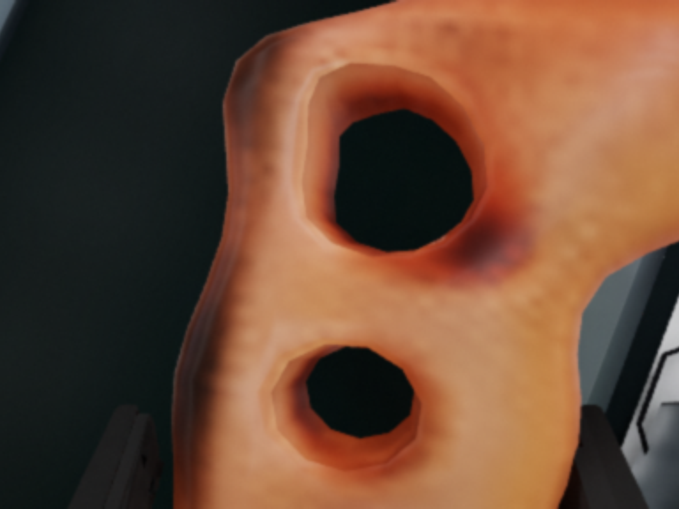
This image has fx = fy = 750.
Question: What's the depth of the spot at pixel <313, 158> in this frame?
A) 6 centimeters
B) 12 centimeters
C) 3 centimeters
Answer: B)

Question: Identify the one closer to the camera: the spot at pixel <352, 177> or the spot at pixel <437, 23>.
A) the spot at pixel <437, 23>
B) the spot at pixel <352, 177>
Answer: A)

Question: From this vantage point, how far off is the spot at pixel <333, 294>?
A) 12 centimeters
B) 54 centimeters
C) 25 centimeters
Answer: A)

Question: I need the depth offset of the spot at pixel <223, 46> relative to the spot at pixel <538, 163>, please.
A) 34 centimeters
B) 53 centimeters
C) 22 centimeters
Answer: A)

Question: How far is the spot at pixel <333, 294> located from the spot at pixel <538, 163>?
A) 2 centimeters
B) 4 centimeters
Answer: B)

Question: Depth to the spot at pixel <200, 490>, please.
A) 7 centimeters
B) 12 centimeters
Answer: B)

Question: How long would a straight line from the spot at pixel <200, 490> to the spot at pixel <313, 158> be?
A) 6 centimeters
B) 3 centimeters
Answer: A)

